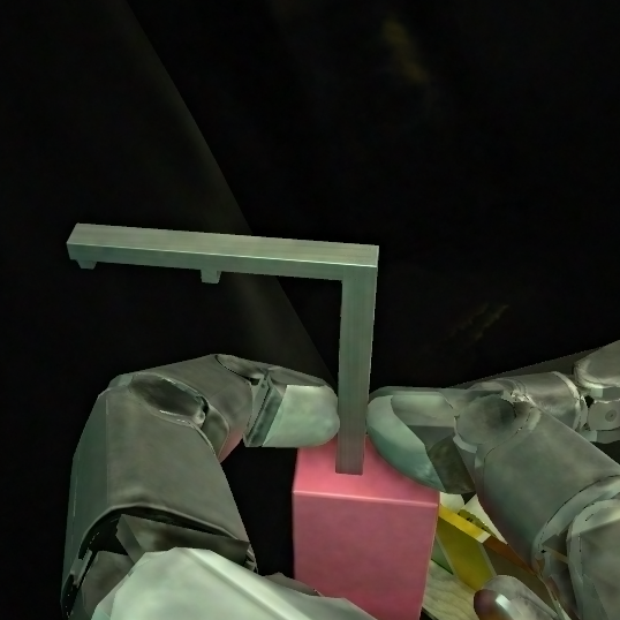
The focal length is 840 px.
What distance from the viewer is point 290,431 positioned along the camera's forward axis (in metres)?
0.164

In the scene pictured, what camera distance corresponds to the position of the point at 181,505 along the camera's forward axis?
102 millimetres

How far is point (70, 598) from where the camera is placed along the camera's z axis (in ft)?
0.324

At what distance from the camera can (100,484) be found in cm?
10.4

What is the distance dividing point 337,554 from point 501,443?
0.065 metres

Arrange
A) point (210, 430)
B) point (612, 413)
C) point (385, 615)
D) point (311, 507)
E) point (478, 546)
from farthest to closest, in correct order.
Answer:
1. point (478, 546)
2. point (612, 413)
3. point (385, 615)
4. point (311, 507)
5. point (210, 430)

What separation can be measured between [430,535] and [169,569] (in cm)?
11.3

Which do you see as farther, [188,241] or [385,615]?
[385,615]

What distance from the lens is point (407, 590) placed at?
8.04 inches

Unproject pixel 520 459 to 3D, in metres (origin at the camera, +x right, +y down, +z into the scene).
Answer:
(0.036, 0.025, 0.143)

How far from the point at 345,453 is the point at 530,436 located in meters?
0.047

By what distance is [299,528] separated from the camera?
191mm

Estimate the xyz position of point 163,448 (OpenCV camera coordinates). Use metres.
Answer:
(-0.020, 0.019, 0.114)

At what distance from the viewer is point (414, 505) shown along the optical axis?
180 millimetres

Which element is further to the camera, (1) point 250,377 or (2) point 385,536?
(2) point 385,536

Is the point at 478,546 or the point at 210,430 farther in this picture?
the point at 478,546

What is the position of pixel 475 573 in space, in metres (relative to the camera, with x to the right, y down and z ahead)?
(0.107, 0.171, 0.548)

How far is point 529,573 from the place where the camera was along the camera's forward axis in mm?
471

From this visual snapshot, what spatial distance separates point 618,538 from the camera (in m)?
0.120

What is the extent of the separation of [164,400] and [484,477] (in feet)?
0.188

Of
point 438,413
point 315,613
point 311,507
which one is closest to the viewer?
point 315,613

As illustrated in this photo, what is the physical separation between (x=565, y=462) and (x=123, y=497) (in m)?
0.075

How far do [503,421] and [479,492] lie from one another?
0.014 m
